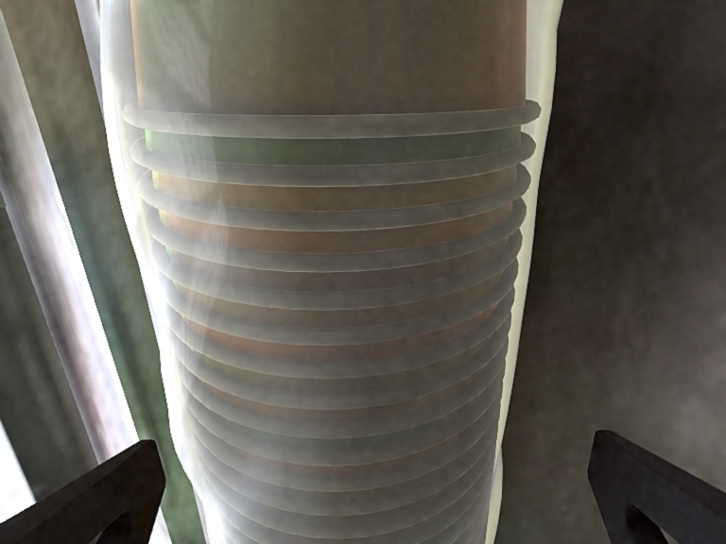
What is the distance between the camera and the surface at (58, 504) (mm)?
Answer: Close to 75 mm.
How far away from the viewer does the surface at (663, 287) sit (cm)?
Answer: It's roughly 11.3 cm from the lens.
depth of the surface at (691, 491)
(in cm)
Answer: Depth: 7.2 cm.
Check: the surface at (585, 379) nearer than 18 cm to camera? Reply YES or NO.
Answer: YES
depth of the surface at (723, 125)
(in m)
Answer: 0.096 m, roughly.
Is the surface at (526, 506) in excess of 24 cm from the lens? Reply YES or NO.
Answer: NO
